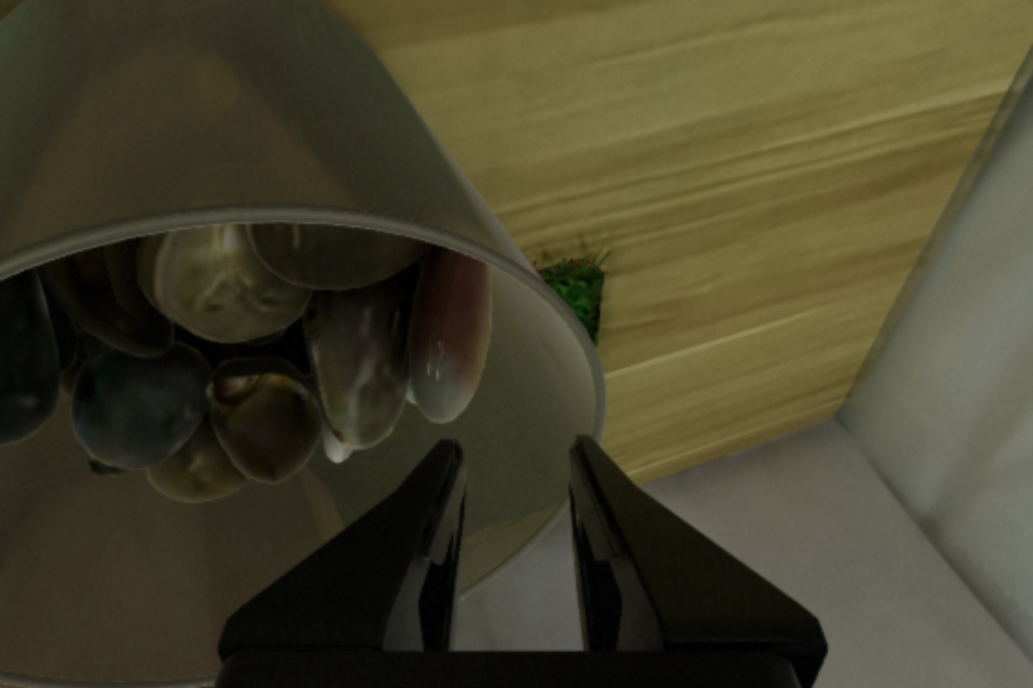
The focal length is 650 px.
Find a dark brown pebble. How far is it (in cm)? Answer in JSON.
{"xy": [287, 426], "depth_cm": 19.7}
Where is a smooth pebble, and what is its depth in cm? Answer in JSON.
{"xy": [455, 331], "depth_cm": 18.7}
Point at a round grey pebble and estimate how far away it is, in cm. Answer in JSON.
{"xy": [160, 393], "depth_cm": 17.9}
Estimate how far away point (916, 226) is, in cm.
43.2
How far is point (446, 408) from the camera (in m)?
0.200
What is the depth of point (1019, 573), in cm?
45.7
